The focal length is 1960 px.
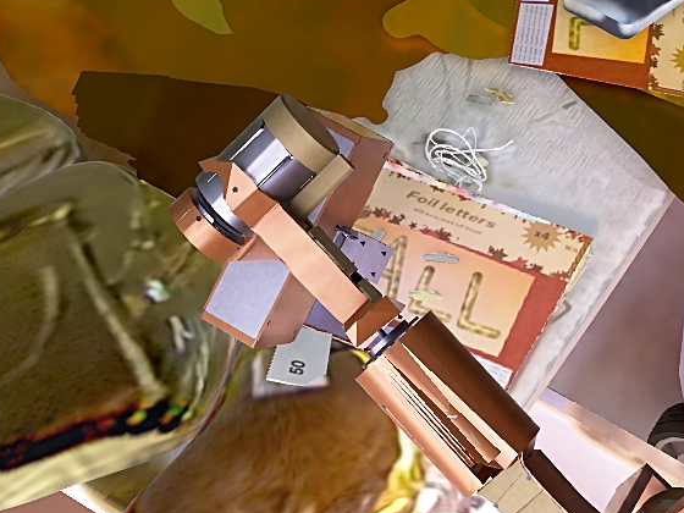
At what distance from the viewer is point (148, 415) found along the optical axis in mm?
1365

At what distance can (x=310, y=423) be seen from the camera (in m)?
1.356

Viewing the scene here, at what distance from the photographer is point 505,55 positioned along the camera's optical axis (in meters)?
1.601

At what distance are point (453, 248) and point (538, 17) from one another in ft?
0.798

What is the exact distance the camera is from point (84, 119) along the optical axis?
146.0cm

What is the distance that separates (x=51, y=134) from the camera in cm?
145.8

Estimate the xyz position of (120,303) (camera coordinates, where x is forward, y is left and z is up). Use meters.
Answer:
(1.387, 0.157, -0.033)

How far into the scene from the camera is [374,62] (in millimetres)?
1604

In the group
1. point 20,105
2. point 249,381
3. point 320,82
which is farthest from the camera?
point 320,82

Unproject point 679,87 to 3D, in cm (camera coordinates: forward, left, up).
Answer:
(157.9, -27.1, 13.6)

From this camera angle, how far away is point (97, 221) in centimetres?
141.0

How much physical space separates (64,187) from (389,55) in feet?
1.073

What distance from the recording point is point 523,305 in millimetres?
1455

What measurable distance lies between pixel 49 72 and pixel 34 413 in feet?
1.027

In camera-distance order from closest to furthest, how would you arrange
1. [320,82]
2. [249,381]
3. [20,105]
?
[249,381] → [20,105] → [320,82]

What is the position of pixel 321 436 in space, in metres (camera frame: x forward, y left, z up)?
(1.351, 0.014, -0.124)

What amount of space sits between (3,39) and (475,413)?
606 millimetres

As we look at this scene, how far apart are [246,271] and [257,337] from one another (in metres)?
0.044

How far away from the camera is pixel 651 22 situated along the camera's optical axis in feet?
5.276

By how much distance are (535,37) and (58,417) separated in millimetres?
525

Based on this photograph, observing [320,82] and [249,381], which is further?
[320,82]
